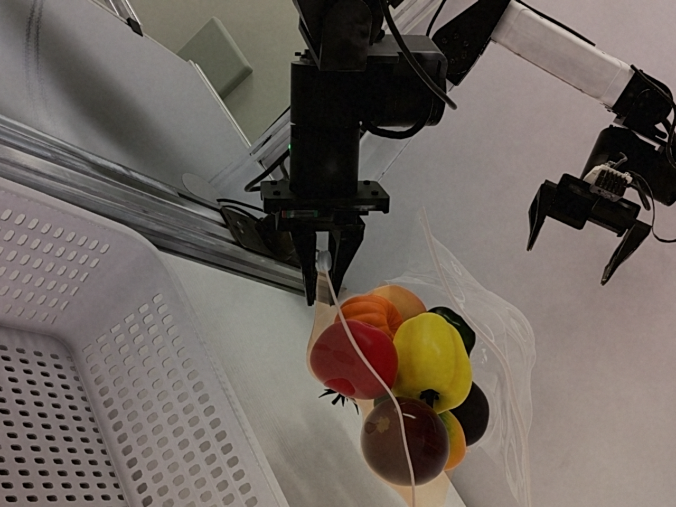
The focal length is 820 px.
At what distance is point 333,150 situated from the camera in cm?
64.6

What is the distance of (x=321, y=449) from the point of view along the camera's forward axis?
90.3 centimetres

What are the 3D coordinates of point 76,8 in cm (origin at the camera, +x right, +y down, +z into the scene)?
(-39.7, -37.2, 124.2)

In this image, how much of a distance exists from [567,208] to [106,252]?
0.632 metres

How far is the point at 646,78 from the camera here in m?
0.998

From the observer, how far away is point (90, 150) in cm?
94.8

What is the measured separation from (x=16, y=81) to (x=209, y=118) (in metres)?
0.521

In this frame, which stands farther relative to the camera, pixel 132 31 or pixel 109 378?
pixel 132 31

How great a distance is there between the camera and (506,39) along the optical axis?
1.036 meters

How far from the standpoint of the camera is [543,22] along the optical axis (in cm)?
103.0

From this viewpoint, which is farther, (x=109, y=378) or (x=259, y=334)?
(x=259, y=334)

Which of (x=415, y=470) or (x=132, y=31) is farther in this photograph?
(x=132, y=31)

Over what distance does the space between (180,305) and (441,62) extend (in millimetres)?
278

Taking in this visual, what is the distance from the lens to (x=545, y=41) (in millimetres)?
1033

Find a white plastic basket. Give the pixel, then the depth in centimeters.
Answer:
[116,289], 64.4 centimeters

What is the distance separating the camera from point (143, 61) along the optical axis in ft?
4.367

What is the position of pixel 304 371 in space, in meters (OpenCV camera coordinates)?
(-0.041, 0.145, 1.011)

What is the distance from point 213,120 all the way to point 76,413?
0.895 meters
